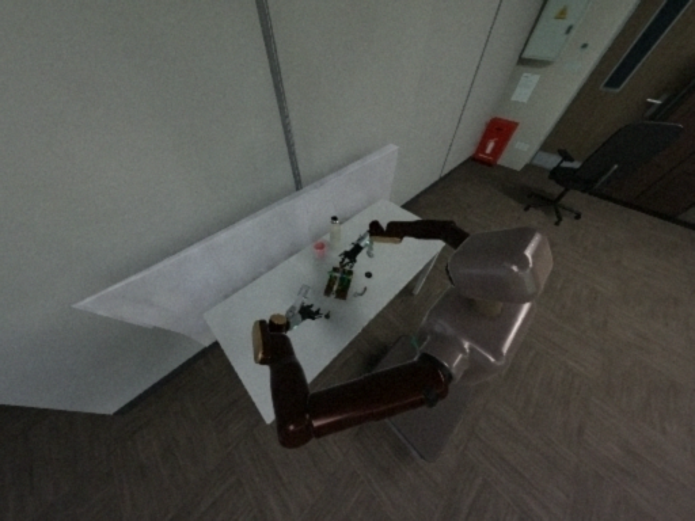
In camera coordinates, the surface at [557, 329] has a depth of 175 cm.
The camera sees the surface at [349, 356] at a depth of 160 cm.
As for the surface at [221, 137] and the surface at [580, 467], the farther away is the surface at [580, 467].
